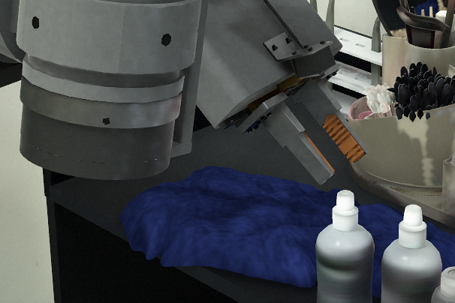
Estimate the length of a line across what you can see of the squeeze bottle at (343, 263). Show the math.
True size: about 4.4 cm
Edges: (316, 263), (373, 263)
Size in the image = 373 - 316 = 57 px
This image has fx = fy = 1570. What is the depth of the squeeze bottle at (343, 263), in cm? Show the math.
Distance from the camera = focal length * true size / size in the image = 1570 * 4.4 / 57 = 121.2 cm
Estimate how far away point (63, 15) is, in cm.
80.5
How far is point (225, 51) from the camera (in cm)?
116.5
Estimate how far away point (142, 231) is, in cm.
135.8
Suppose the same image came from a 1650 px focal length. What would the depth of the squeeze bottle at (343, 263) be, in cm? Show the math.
Distance from the camera = focal length * true size / size in the image = 1650 * 4.4 / 57 = 127.4 cm
